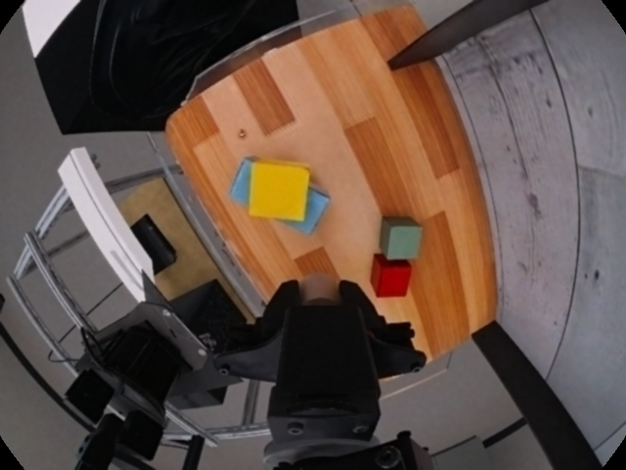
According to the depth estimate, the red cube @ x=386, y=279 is 21.2 cm from the camera.
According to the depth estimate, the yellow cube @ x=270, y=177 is 12.5 cm from the camera.
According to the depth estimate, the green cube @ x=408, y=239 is 20.1 cm from the camera.
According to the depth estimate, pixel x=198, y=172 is 20.7 cm from the camera.
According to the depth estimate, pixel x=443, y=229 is 22.9 cm from the camera.
